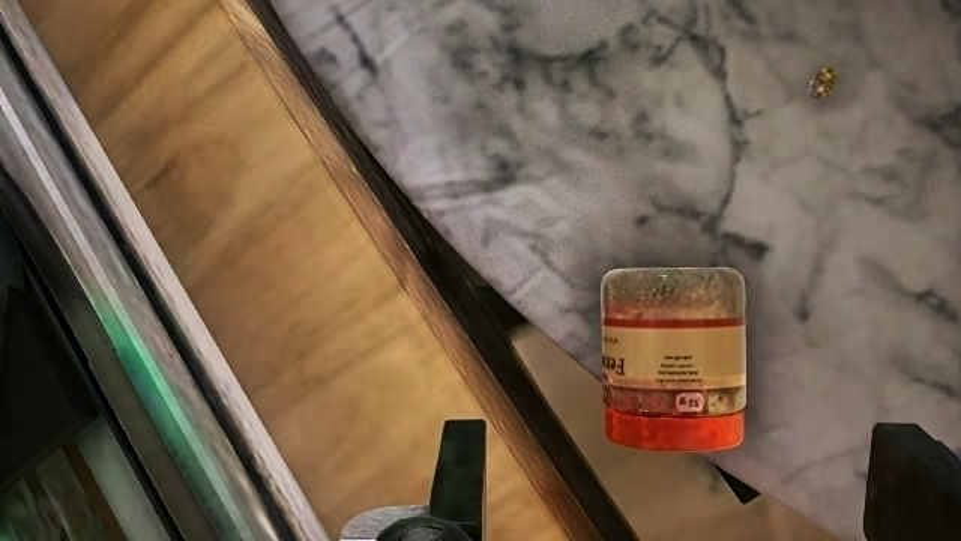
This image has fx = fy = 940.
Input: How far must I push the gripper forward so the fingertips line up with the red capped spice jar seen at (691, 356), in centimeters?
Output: 11.1 cm more.
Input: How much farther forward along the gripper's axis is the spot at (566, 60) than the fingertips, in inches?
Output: Roughly 7.5 in.
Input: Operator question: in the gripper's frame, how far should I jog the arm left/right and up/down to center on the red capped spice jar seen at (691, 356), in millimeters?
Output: You'd move 28 mm right and 18 mm down.
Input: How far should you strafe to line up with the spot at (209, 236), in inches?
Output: 5.1 in left.
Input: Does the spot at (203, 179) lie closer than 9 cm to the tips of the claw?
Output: no
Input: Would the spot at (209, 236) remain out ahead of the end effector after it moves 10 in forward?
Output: no
